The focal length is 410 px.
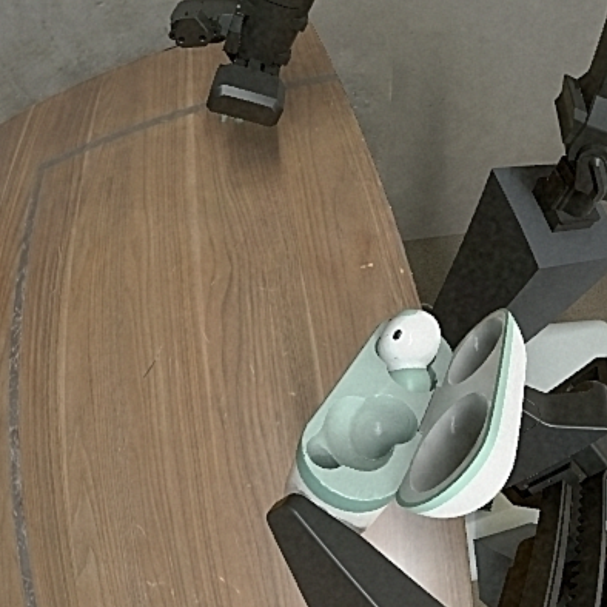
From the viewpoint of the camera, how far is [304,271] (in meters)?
0.420

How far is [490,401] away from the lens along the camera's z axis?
63mm

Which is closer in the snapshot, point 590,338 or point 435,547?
point 435,547

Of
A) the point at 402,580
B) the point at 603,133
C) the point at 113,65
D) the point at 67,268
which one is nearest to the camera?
the point at 402,580

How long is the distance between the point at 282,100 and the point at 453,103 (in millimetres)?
734

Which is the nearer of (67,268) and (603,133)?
(603,133)

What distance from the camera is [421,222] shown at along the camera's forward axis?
4.343 ft

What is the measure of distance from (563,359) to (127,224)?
3.075 feet

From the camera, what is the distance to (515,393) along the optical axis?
0.067 meters

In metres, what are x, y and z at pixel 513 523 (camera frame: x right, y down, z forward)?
(0.465, 0.449, 0.715)

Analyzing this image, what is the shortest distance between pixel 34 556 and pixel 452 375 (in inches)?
18.75

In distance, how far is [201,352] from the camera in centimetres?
39.7

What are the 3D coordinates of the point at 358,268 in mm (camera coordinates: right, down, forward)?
(55, -35, 415)

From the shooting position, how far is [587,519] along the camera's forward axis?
0.094 metres

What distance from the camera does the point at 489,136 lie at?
0.971 metres

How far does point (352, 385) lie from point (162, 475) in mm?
336

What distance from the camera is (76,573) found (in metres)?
0.313
